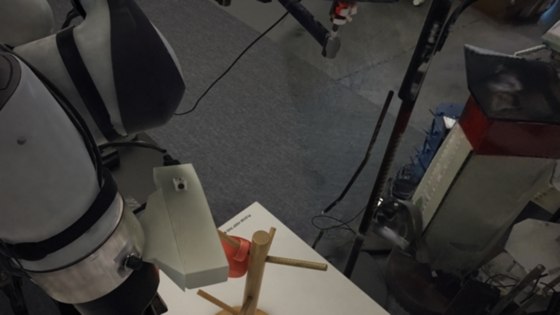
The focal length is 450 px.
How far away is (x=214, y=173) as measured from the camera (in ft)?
6.871

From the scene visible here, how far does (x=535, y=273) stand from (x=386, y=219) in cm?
52.9

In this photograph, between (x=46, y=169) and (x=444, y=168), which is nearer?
(x=46, y=169)

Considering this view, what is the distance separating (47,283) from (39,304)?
1.457 m

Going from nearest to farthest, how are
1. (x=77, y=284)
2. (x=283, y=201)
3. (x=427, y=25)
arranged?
(x=77, y=284)
(x=427, y=25)
(x=283, y=201)

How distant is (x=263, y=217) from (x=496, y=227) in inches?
35.24

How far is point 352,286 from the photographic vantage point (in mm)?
923

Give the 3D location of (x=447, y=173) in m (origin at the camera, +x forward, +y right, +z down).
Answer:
(1.364, 0.507, 0.049)

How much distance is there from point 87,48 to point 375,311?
0.750 meters

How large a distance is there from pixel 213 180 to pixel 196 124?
0.395 m

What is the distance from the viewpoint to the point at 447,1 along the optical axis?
0.793 meters

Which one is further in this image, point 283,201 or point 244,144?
point 244,144

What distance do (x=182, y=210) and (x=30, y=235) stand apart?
5.02 inches

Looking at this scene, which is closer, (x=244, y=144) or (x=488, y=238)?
(x=488, y=238)

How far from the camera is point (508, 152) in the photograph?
1251 millimetres

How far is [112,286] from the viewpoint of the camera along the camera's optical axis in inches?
13.62

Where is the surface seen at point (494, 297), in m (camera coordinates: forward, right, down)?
(1.309, 0.623, 0.406)

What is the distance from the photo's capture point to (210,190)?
201.9 centimetres

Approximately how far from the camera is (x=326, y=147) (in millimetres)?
2320

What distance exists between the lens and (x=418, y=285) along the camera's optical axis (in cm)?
170.5

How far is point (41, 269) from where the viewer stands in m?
0.313

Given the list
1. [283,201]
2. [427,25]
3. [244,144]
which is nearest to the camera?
[427,25]

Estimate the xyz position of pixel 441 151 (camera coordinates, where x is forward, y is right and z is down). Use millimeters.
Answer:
(1399, 500, -18)
